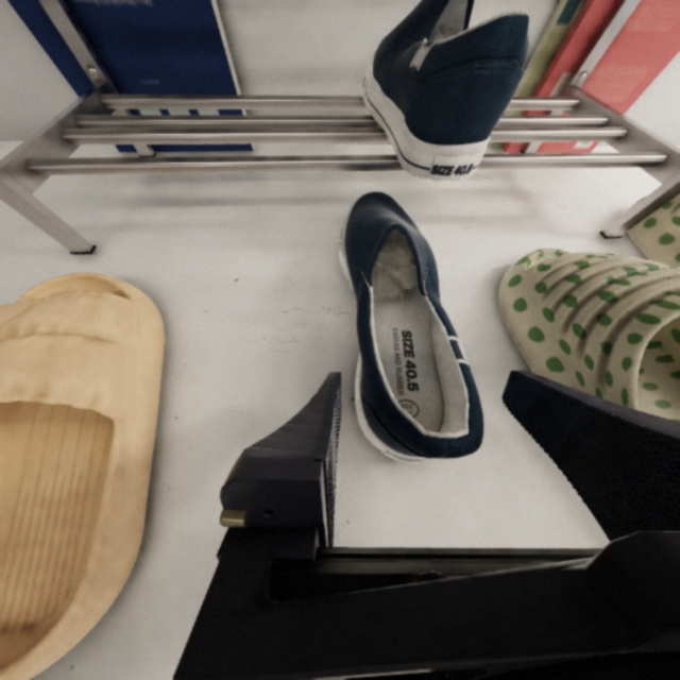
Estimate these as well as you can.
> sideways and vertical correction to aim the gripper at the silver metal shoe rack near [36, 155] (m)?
Shift it 0.33m to the left and 0.15m up.
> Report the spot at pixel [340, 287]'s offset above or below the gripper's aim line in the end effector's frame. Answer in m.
It's 0.04m up.
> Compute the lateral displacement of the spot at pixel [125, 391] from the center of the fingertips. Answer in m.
That's 0.19m to the left.
